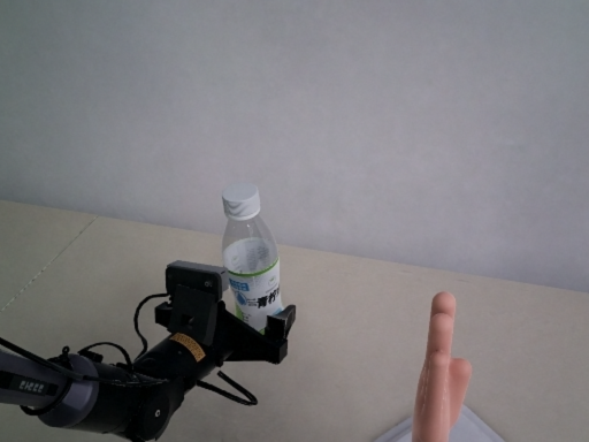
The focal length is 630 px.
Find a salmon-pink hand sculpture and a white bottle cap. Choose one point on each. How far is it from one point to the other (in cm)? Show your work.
Salmon-pink hand sculpture: pixel (434, 411), depth ≈ 46.2 cm
White bottle cap: pixel (237, 196), depth ≈ 68.4 cm
Gap across the image ≈ 23.5 cm
Depth gap = 68.4 - 46.2 = 22.2 cm
Total distance = √(gap across the image² + depth gap²) = √(23.5² + 22.2²) = 32.3 cm
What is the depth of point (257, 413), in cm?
72.5
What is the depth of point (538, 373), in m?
0.74
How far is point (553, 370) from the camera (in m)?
0.74
